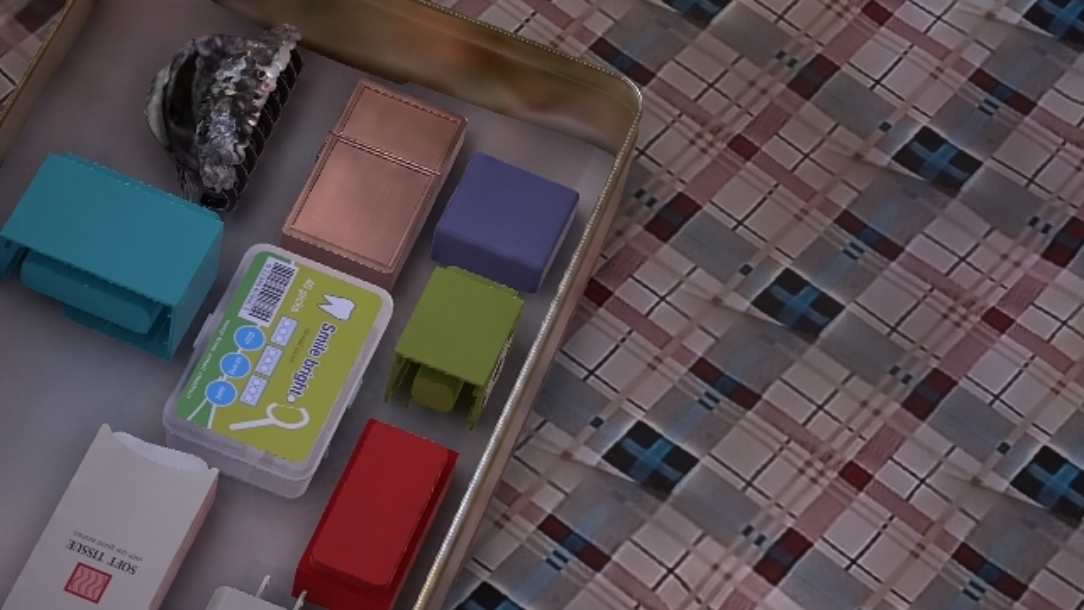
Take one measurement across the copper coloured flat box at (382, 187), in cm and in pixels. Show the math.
Real size ≈ 4.4 cm
Opposite edges: (316, 155), (429, 210)
Size in pixels = sqrt((429 - 316)^2 + (210 - 155)^2) = 126 px
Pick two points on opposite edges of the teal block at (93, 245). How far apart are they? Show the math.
Real size ≈ 7.1 cm
Opposite edges: (11, 212), (208, 292)
Size in pixels = sqrt((208 - 11)^2 + (292 - 212)^2) = 213 px
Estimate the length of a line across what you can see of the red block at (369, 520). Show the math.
Real size ≈ 3.3 cm
Opposite edges: (328, 502), (421, 545)
Size in pixels = sqrt((421 - 328)^2 + (545 - 502)^2) = 102 px
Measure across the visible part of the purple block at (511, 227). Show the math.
Real size ≈ 4.1 cm
Opposite edges: (449, 202), (558, 247)
Size in pixels = sqrt((558 - 449)^2 + (247 - 202)^2) = 118 px
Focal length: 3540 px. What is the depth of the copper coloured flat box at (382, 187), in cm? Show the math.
Depth = focal length * real size / size in pixels = 3540 * 4.4 / 126 = 123.6 cm
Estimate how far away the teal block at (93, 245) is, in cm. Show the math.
Depth = focal length * real size / size in pixels = 3540 * 7.1 / 213 = 118.0 cm
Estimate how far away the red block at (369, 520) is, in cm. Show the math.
Depth = focal length * real size / size in pixels = 3540 * 3.3 / 102 = 114.5 cm
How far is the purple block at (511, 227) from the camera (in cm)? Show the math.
Depth = focal length * real size / size in pixels = 3540 * 4.1 / 118 = 123.0 cm
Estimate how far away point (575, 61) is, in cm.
121.5
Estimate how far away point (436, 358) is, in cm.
115.7
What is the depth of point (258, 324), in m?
1.168
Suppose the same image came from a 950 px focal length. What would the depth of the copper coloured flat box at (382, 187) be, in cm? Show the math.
Depth = focal length * real size / size in pixels = 950 * 4.4 / 126 = 33.2 cm
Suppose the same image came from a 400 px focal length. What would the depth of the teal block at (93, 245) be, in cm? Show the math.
Depth = focal length * real size / size in pixels = 400 * 7.1 / 213 = 13.3 cm
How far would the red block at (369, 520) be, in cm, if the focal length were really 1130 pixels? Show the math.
Depth = focal length * real size / size in pixels = 1130 * 3.3 / 102 = 36.6 cm
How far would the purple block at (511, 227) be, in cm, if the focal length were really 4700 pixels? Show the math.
Depth = focal length * real size / size in pixels = 4700 * 4.1 / 118 = 163.3 cm
